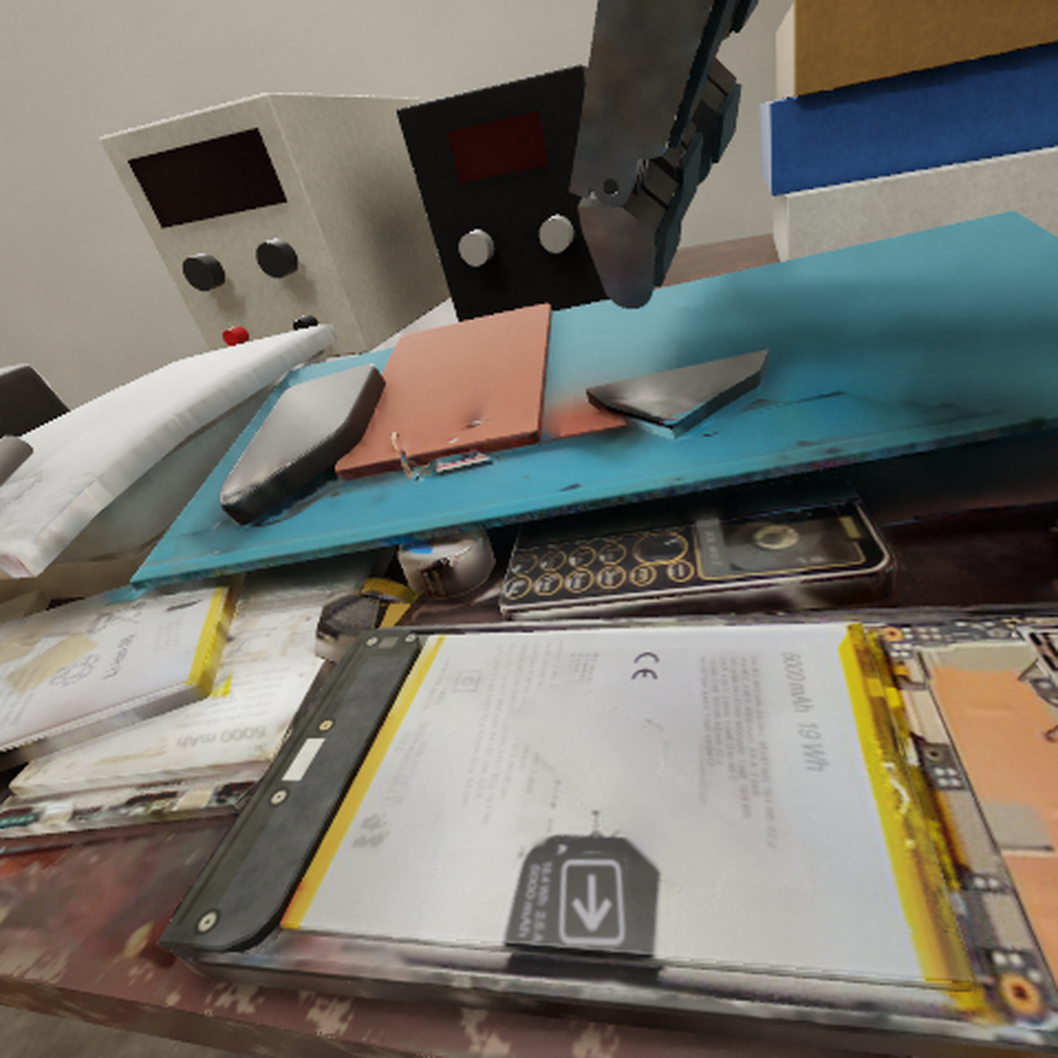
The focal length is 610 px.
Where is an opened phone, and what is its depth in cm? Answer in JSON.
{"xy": [1001, 900], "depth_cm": 8.1}
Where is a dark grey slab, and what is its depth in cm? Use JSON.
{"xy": [331, 430], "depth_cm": 19.0}
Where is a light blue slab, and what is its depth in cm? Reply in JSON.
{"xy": [1048, 349], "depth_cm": 16.3}
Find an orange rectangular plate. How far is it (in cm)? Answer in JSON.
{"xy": [490, 362], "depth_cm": 22.0}
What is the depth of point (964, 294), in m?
0.193
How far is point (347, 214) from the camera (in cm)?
41.9
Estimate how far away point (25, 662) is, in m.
0.161
